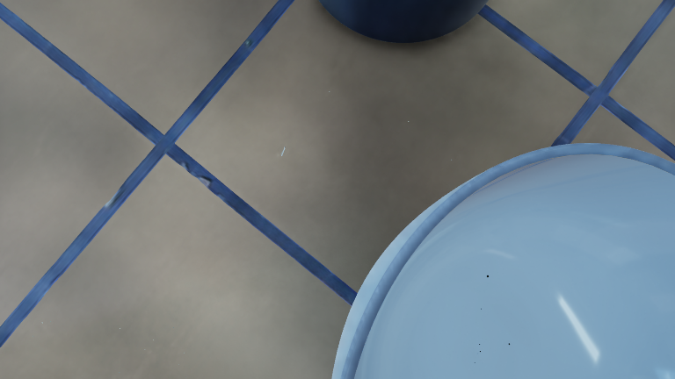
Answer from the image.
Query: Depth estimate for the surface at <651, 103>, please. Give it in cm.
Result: 27.8 cm
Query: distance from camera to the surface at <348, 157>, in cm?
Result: 27.3 cm
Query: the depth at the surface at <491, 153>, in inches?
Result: 10.8 in
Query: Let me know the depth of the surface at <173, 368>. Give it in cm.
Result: 26.0 cm
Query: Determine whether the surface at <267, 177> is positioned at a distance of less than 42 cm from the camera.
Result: yes
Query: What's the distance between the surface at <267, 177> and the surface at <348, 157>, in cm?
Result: 6.3 cm
